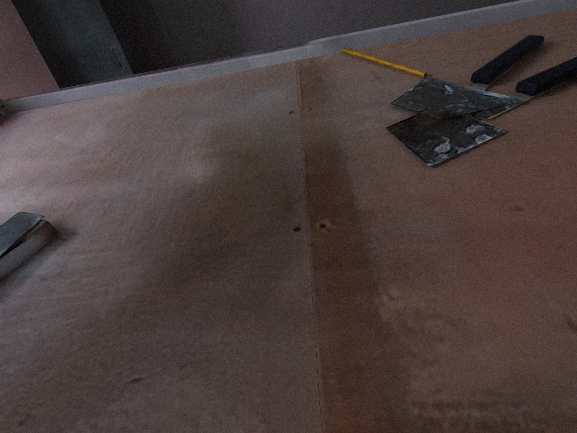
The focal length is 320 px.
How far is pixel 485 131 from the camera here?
363 mm

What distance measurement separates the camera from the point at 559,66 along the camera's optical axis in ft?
1.364

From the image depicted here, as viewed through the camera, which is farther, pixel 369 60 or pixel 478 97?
pixel 369 60

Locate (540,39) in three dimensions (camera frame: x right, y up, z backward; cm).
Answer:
(38.7, 27.2, -49.2)

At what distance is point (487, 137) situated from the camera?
35.4 centimetres

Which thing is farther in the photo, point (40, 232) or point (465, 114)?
point (465, 114)

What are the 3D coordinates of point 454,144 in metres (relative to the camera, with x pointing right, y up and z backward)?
(0.184, 0.080, -0.355)

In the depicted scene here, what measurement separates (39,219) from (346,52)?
1.908ft

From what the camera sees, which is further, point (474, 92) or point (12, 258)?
point (474, 92)

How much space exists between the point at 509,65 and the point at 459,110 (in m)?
0.139

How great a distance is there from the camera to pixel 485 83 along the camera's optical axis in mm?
441

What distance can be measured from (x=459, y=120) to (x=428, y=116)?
37 millimetres

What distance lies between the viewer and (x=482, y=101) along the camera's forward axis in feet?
1.338

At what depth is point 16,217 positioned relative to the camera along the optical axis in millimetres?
365

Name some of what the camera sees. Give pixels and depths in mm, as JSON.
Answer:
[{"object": "yellow pencil", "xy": [403, 68], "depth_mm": 524}, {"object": "scraper", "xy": [433, 98], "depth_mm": 435}]

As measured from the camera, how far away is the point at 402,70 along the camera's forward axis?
52.9 cm

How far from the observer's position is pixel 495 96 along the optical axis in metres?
0.412

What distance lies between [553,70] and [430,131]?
193mm
